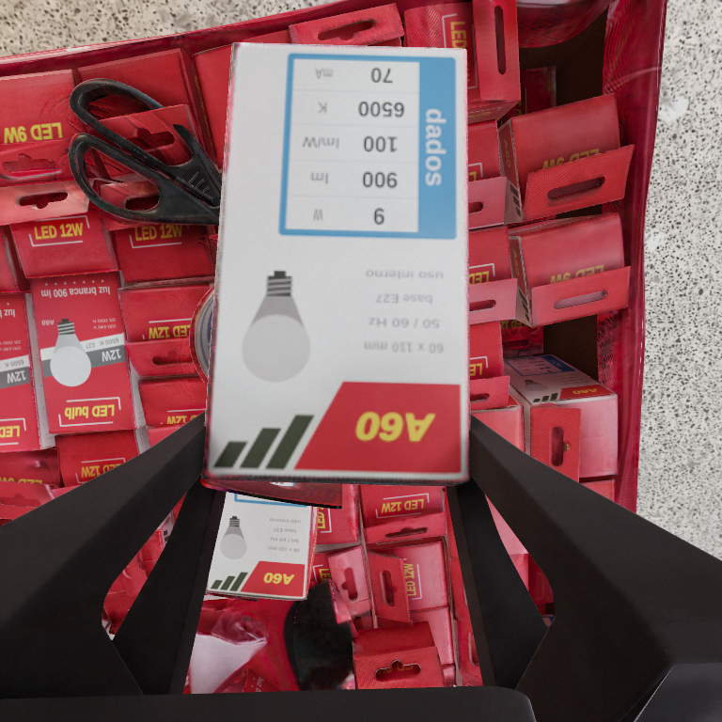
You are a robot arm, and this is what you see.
Question: The spot at pixel (700, 294) vs the box @ (303, 305): how much deeper into the scene is the first?
Answer: 44.0 inches.

Question: ok so the spot at pixel (397, 373) and the black handled scissors @ (196, 173), which one is further away from the camera in this shot
Answer: The black handled scissors @ (196, 173).

Question: Answer this for the image: the spot at pixel (219, 182) closer to the camera than the spot at pixel (668, 472)? True or false?
Answer: True.

Question: Find the depth of the spot at pixel (700, 198).
Answer: 45.7 inches.

Question: Compute the depth of the spot at pixel (161, 392) in camera coordinates.
Answer: 11.3 inches.

Question: Please tell me the depth of the spot at pixel (682, 414) as seen from the camera.
Answer: 50.9 inches.

Question: Checking: how far is the spot at pixel (700, 294) from the black handled scissors @ (196, 173)?
Answer: 56.6 inches.

Question: Could you tell me how far apart the box @ (303, 305) and the spot at pixel (219, 182) really are?
Answer: 7.1 inches.

